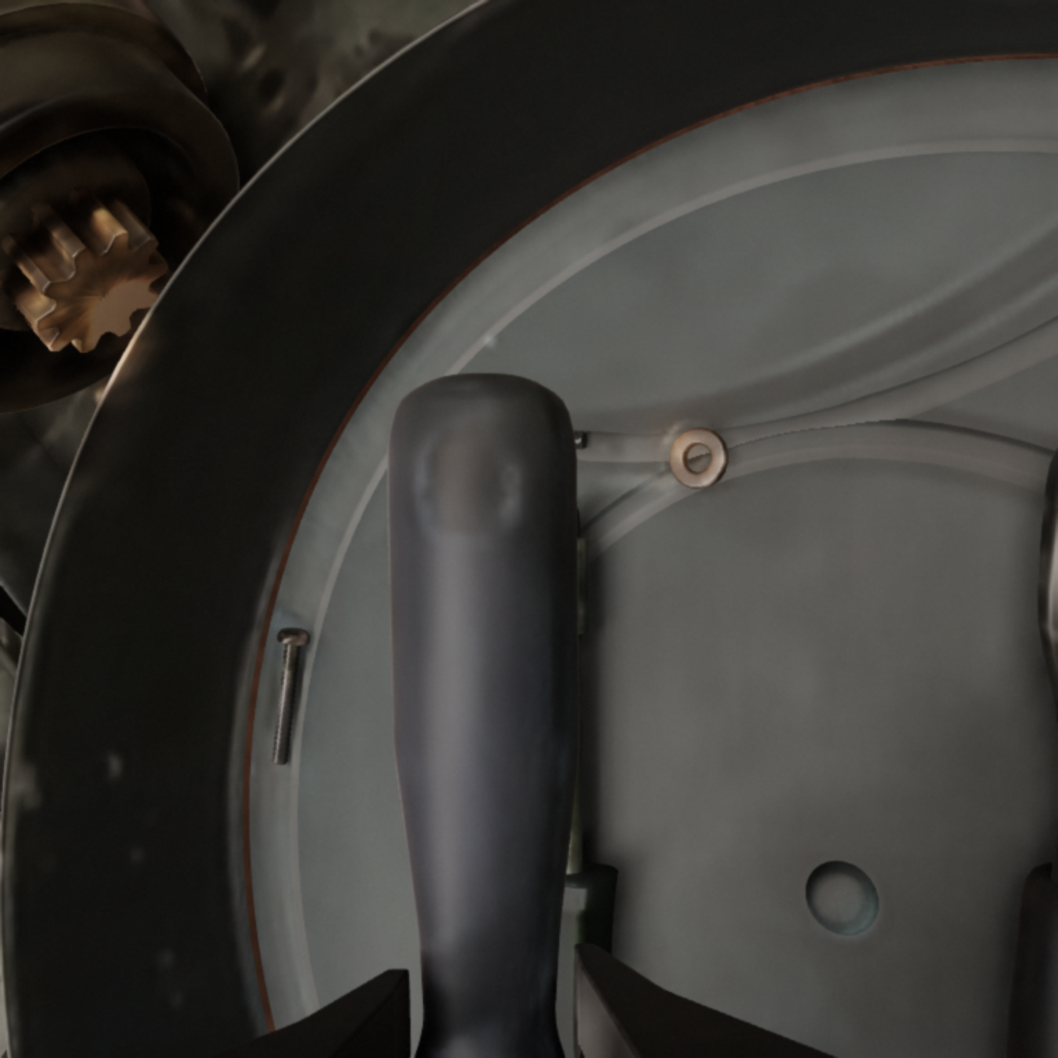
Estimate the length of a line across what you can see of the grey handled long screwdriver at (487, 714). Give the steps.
Actual span ≈ 2.3 cm
Opposite edges: (392, 716), (578, 714)
Apparent span = √((578 - 392)² + (716 - 714)²) = 186 px
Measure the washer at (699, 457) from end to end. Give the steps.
Actual span ≈ 1.2 cm
Opposite edges: (699, 427), (699, 489)
Apparent span = 489 - 427 = 62 px
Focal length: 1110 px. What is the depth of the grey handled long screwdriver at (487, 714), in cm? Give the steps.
Distance from the camera = focal length × actual span / apparent span = 1110 × 2.3 / 186 = 13.7 cm
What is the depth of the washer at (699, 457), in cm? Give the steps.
Distance from the camera = focal length × actual span / apparent span = 1110 × 1.2 / 62 = 21.5 cm
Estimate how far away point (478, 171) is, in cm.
21.8
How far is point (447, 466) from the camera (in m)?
0.130
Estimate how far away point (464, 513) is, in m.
0.129
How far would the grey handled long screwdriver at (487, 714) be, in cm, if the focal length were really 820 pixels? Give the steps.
Distance from the camera = focal length × actual span / apparent span = 820 × 2.3 / 186 = 10.1 cm
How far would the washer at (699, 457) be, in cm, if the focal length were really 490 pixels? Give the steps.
Distance from the camera = focal length × actual span / apparent span = 490 × 1.2 / 62 = 9.5 cm
